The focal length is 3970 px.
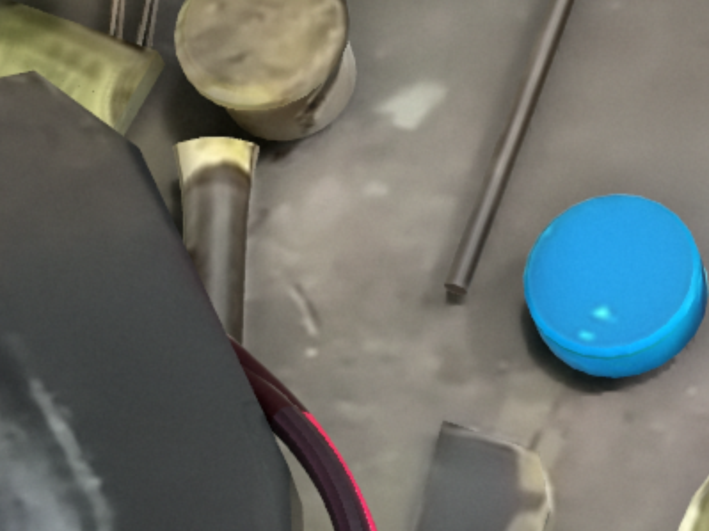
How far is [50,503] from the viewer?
66.8cm

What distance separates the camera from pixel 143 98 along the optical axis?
747 millimetres

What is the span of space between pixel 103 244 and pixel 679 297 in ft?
0.332

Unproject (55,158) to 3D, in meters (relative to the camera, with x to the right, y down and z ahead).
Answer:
(-0.053, -0.019, 0.710)

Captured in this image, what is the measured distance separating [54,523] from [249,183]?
90 millimetres

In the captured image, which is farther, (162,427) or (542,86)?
(542,86)

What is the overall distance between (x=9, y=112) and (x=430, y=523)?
108mm

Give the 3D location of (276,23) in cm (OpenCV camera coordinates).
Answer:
(-1.4, -4.4, 72.1)

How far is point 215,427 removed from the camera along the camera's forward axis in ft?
2.200

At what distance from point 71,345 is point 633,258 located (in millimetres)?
100

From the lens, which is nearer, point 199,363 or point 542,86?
point 199,363

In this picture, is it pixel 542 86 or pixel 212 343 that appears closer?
pixel 212 343

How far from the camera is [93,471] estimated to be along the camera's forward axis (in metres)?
0.670

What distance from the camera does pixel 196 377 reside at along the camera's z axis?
67.7 centimetres

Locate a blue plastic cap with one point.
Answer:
(608, 318)

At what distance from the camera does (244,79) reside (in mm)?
717

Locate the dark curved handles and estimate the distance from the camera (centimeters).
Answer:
(347,517), 64.4 centimeters

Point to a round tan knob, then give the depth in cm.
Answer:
(238, 20), 72.3 cm

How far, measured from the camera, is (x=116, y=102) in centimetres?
74.3

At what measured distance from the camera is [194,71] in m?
0.722
